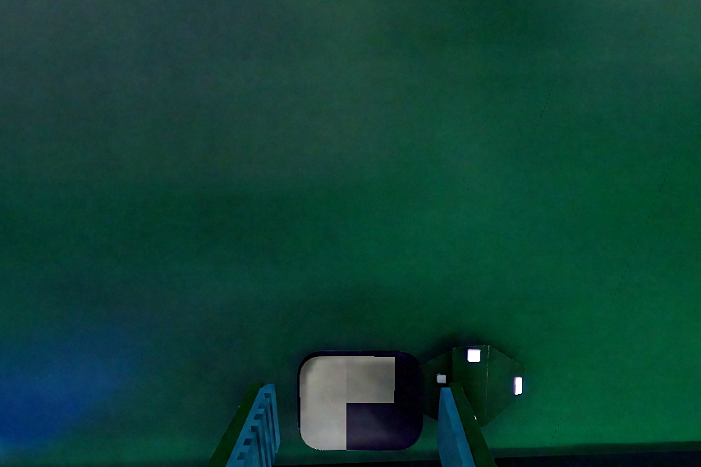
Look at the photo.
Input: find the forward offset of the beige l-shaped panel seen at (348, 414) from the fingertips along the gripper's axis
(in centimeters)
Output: 0.6 cm
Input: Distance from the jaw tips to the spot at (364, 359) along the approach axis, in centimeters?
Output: 1.0 cm
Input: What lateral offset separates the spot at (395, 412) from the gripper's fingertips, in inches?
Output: 0.5 in to the right
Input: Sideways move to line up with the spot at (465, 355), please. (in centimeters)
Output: 3.7 cm to the right
